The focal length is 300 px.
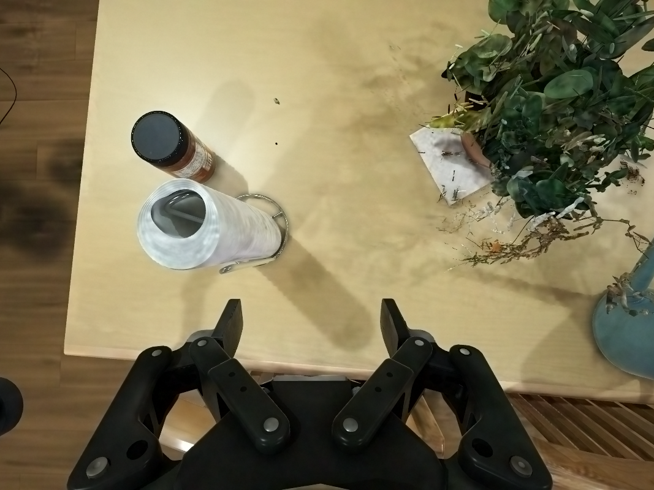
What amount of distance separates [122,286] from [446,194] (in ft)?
1.947

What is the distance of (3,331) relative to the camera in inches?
47.99

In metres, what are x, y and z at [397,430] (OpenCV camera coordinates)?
(0.024, 0.063, 0.102)

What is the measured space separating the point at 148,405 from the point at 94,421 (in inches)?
62.61

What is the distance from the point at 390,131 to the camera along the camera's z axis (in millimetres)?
528

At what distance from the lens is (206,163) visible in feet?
1.565

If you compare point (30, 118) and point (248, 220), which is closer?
point (248, 220)

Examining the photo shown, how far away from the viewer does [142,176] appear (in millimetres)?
518

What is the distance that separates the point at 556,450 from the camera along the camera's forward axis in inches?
17.46

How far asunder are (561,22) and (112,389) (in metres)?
1.701

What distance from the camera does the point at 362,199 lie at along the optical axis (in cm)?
52.2

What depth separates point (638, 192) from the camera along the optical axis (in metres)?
0.529

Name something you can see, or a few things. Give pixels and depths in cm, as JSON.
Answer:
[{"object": "green plant", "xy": [521, 94], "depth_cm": 32.1}, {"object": "jar", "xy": [200, 163], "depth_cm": 46.0}, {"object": "paper towel holder", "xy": [235, 266], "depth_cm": 28.7}]

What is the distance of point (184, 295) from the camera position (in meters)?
0.511

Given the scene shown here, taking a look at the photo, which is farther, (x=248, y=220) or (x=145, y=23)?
(x=145, y=23)

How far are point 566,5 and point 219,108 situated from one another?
537 mm

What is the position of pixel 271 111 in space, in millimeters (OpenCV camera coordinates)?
(-101, -241, 526)

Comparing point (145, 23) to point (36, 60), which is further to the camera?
point (36, 60)
